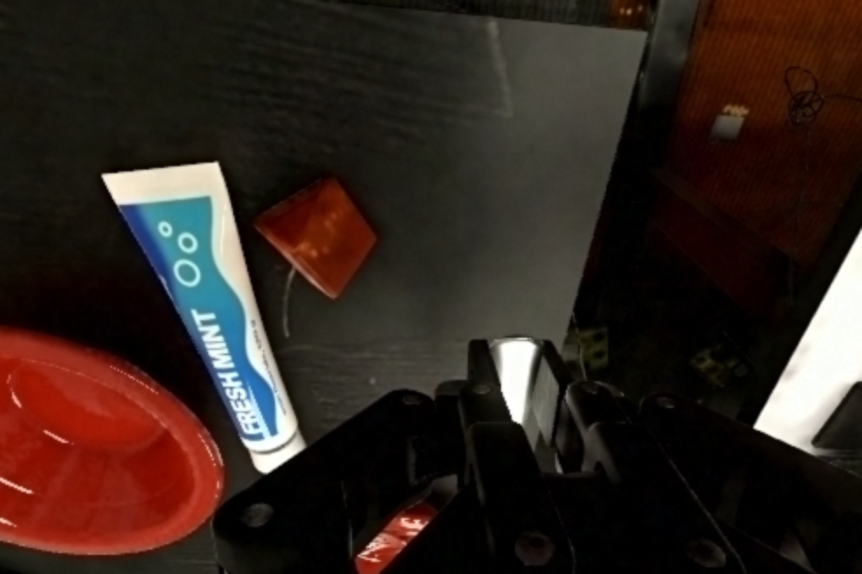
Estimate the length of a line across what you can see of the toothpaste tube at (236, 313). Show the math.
Physical span ≈ 15.8 cm
Endpoints: (158, 168), (297, 426)
Span in pixels = √((297 - 158)² + (426 - 168)²) = 293 px
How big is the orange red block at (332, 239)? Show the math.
Physical span ≈ 4.6 cm
Endpoints: (290, 197), (358, 265)
Span in pixels = √((358 - 290)² + (265 - 197)²) = 96 px
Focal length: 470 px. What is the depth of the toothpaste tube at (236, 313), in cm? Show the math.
Distance = focal length × physical span / span in pixels = 470 × 15.8 / 293 = 25.3 cm
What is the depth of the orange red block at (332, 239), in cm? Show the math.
Distance = focal length × physical span / span in pixels = 470 × 4.6 / 96 = 22.5 cm
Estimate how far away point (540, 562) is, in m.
0.07
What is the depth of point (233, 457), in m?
0.34
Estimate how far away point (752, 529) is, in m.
0.11
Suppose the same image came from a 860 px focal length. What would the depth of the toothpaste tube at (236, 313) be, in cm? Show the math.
Distance = focal length × physical span / span in pixels = 860 × 15.8 / 293 = 46.4 cm
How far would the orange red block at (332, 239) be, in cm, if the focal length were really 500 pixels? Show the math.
Distance = focal length × physical span / span in pixels = 500 × 4.6 / 96 = 24.0 cm
